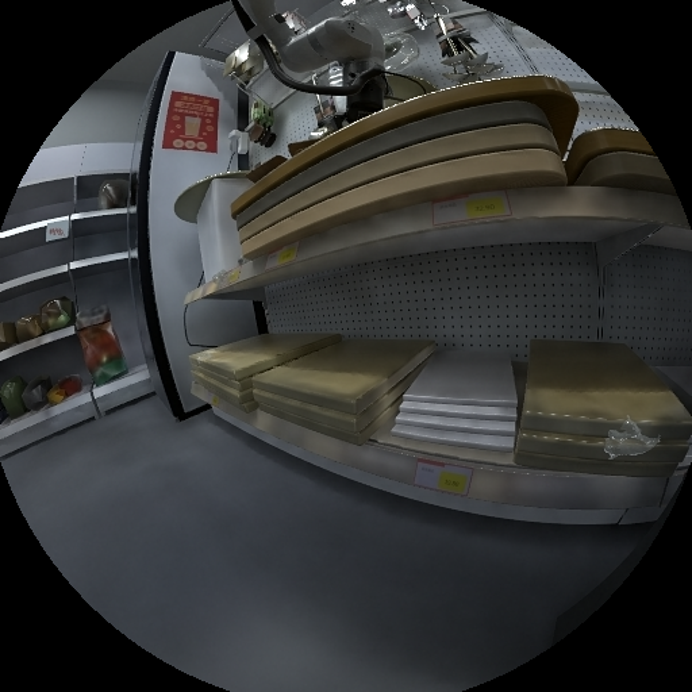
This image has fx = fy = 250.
### am i right that the dark grey board at (508,112) is further from camera than the round olive tray at (189,210)
Format: JSON
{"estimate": false}

### how far the round olive tray at (189,210) from the dark grey board at (508,112)
Measure in cm. Format: JSON
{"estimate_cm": 90.0}

### how far the spot at (392,485) from the small white board at (464,372)
Measure in cm. Format: JSON
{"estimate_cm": 24.7}

### Distance of the spot at (565,389) from the lens, in cm? Format: JSON
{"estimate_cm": 22.8}

### I want the one farther from the camera, the spot at (207,457) or the small white board at (464,372). Format: JSON
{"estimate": "spot at (207,457)"}

